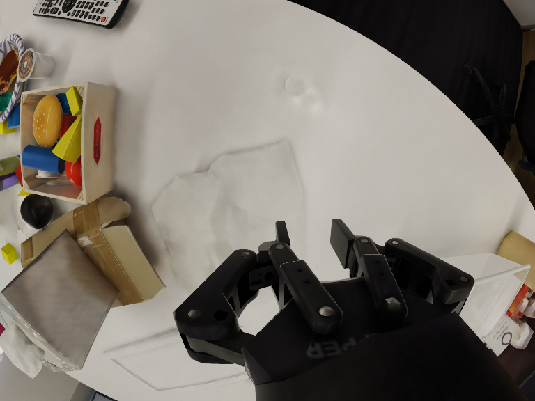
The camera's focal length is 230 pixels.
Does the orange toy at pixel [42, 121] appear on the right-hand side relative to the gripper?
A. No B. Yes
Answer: A.
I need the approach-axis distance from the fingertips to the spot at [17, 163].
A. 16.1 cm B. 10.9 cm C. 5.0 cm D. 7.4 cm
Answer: D.
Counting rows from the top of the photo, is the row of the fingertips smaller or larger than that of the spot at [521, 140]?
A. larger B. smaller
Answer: A.
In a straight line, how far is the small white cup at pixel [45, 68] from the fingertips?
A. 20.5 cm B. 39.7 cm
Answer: B.
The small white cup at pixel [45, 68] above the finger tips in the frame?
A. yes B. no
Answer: A.
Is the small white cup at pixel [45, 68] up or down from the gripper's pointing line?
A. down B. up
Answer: B.
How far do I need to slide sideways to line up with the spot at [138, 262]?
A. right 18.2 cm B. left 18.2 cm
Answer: B.
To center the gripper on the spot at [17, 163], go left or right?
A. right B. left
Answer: B.
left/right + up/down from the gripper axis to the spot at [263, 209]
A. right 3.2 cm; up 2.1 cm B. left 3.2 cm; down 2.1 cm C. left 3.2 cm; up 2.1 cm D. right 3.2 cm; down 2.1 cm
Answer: B.
